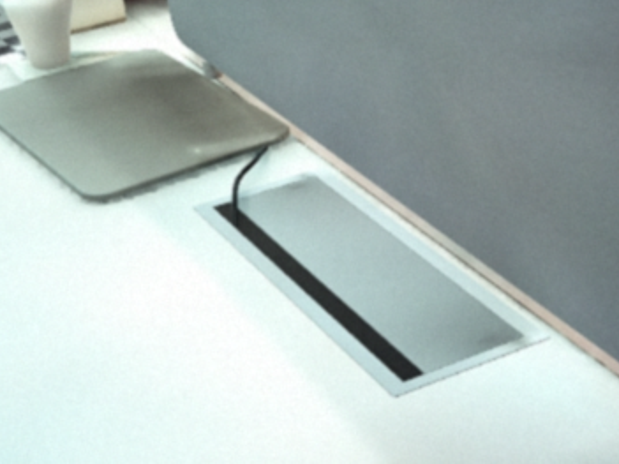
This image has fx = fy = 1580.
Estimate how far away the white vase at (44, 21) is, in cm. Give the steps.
Actual span ≈ 7.0 cm
Opposite edges: (9, 21), (72, 21)
Span in pixels = 72 − 9 = 63 px
Depth = focal length × actual span ÷ span in pixels = 1580 × 7.0 ÷ 63 = 175.6 cm
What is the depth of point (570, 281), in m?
1.15
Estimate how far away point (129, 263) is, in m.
1.37
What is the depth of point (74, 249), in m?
1.41
